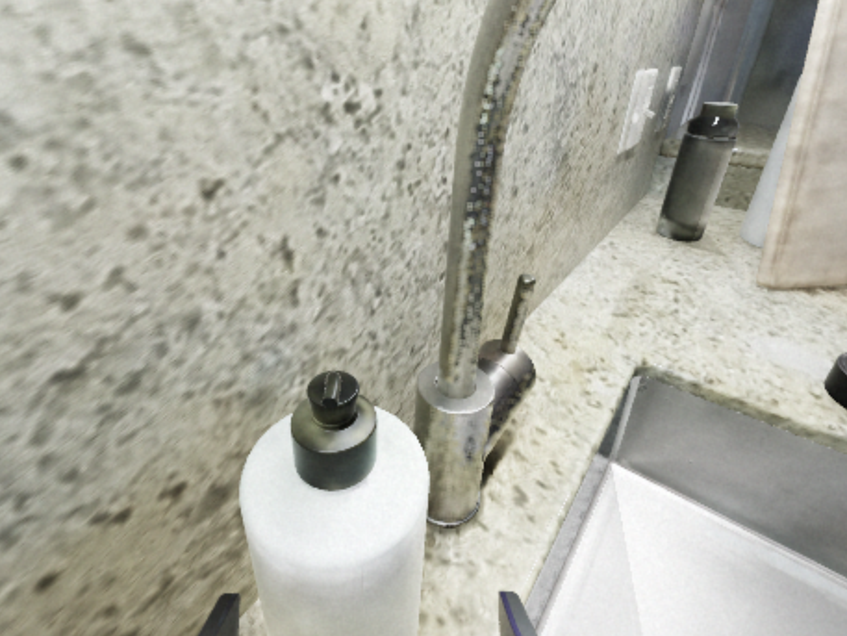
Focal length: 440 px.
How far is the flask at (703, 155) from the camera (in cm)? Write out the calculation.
Real span ≈ 22.1 cm
Opposite edges: (675, 240), (721, 102)
Span in pixels = √((721 - 675)² + (240 - 102)²) = 145 px
Distance from the camera = focal length · real span / span in pixels = 440 · 22.1 / 145 = 67.1 cm
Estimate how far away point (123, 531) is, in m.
0.178
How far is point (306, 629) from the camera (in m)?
0.134
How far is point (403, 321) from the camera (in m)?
0.305
